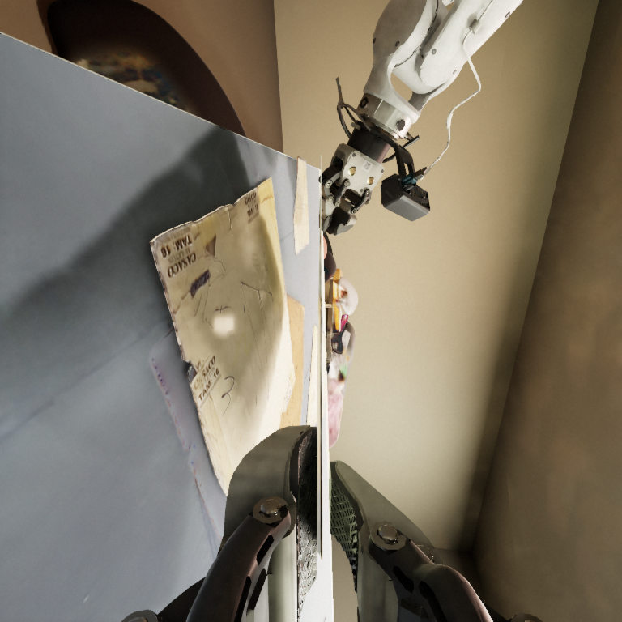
Which one is farther, camera-wise: the spot at pixel (142, 244) or the spot at pixel (421, 554)? -> spot at pixel (142, 244)
What depth does the camera see the spot at pixel (103, 160) at, in centimeters? -> 11.7
What's the depth of the spot at pixel (397, 24) in this frame, in centimeters? -> 33.7
How far from the camera would you say the spot at pixel (222, 151) is, in centimeters? -> 21.5
Where along the depth axis is the spot at pixel (299, 198), counting from the camera, in centimeters? -> 47.2
